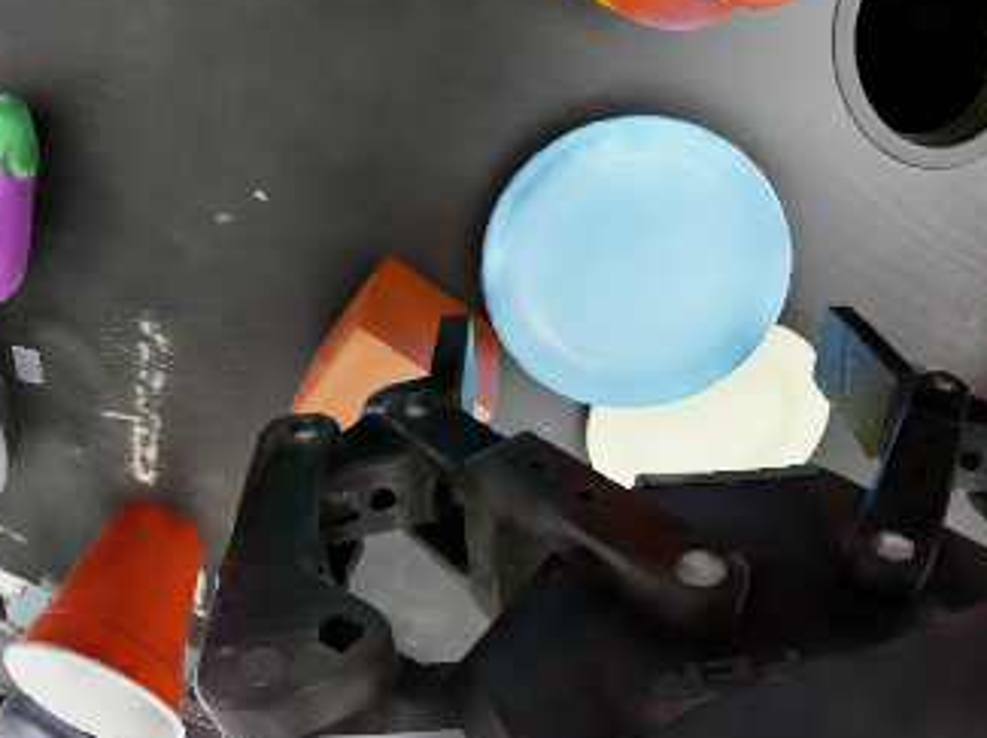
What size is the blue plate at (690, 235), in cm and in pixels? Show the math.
Physical size ~ 9.8 cm
Opposite edges: (480, 262), (789, 262)
Size in the image = 789 - 480 = 309 px
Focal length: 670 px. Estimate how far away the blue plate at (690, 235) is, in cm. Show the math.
Depth = focal length * physical size / size in the image = 670 * 9.8 / 309 = 21.2 cm
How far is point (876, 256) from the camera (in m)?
0.220
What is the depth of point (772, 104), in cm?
19.2
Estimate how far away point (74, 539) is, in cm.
29.1
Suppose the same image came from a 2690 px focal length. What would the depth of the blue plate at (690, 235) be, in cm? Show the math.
Depth = focal length * physical size / size in the image = 2690 * 9.8 / 309 = 85.3 cm
